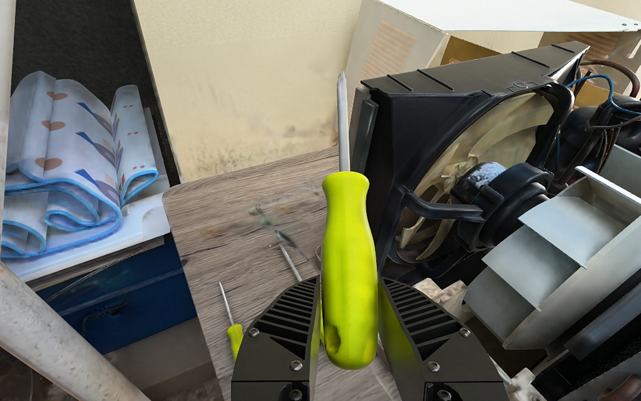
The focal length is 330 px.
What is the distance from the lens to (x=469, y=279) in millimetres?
464

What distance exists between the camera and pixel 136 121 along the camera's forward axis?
0.772 metres

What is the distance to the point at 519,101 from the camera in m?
0.324

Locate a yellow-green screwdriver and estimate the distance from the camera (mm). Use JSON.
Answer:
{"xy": [356, 244], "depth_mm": 150}

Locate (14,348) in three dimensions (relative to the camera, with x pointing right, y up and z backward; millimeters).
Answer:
(-438, -211, -480)

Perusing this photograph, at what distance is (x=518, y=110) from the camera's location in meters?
0.369

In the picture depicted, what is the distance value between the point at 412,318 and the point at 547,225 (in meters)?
0.205

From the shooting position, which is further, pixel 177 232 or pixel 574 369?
pixel 177 232

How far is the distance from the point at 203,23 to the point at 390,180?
0.404 metres

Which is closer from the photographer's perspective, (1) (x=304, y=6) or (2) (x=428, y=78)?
(2) (x=428, y=78)

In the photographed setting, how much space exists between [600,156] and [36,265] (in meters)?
0.874

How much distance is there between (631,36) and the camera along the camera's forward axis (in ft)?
1.962

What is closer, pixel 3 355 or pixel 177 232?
pixel 177 232

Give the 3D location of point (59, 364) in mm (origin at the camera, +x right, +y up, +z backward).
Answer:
(-417, -263, -535)

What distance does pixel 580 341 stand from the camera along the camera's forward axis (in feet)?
0.762

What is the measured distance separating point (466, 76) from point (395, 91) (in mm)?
91

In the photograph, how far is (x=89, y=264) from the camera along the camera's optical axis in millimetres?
630

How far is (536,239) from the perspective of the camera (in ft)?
0.934
